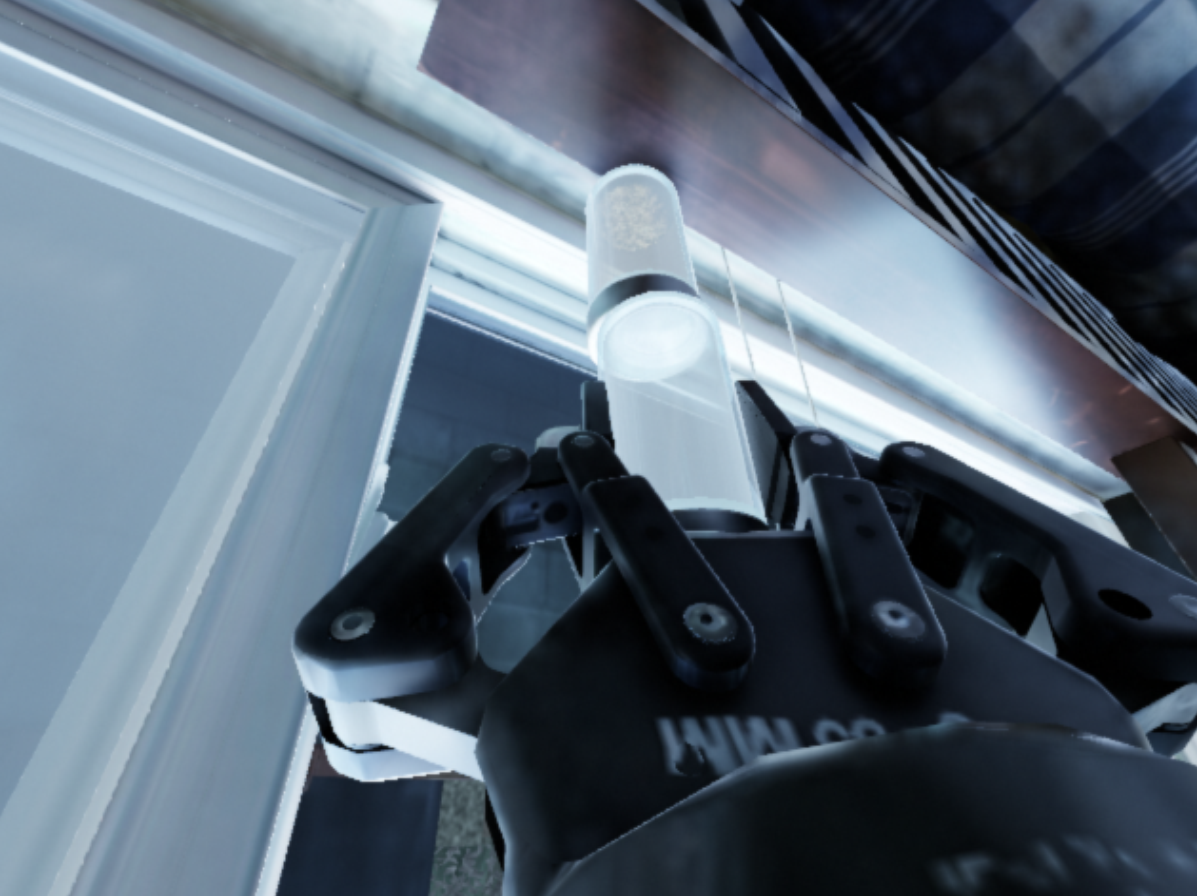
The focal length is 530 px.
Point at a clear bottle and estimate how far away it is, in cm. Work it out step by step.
Pixel: (630, 225)
Opposite edges: (586, 239), (682, 226)
Apparent size = √((682 − 586)² + (239 − 226)²) = 97 px
True size ≈ 3.9 cm
Depth = focal length × true size ÷ apparent size = 530 × 3.9 ÷ 97 = 21.3 cm
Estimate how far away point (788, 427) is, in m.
0.135
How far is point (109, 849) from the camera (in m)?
0.109
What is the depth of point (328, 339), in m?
0.202
